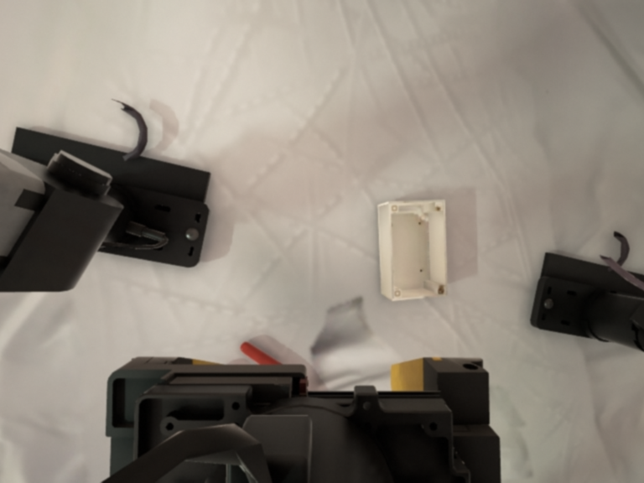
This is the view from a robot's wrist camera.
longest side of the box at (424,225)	112 mm.
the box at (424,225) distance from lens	396 mm.
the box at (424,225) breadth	75 mm.
